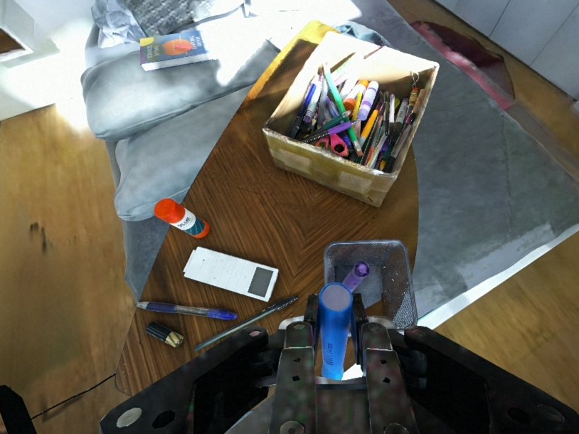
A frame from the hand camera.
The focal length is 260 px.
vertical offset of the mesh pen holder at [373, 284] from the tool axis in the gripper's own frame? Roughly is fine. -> down 7cm
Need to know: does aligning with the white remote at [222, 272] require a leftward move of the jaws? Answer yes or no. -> yes
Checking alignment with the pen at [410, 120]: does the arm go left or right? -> right
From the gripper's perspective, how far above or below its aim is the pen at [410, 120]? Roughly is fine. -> up 18cm
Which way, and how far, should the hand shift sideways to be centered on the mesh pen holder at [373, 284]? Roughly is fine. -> right 6cm
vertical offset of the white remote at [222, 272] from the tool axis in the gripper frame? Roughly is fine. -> down 5cm
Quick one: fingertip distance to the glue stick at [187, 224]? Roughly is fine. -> 28cm
